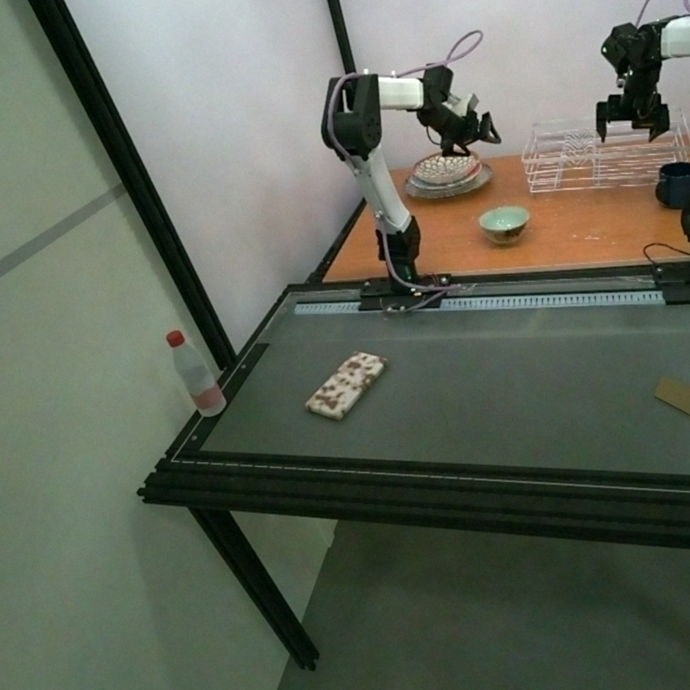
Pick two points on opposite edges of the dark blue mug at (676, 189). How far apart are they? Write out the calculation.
Physical size ≈ 12.0 cm
Edges: (673, 210), (681, 161)
Apparent size = √((681 - 673)² + (210 - 161)²) = 50 px
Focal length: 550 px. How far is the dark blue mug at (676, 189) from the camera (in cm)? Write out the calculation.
Distance from the camera = focal length × physical size / apparent size = 550 × 12.0 / 50 = 132.0 cm
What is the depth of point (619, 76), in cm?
108.7
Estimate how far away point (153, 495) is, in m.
0.86
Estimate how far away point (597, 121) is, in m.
1.13
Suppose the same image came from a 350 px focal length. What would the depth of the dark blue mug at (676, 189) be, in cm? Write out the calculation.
Distance from the camera = focal length × physical size / apparent size = 350 × 12.0 / 50 = 84.0 cm
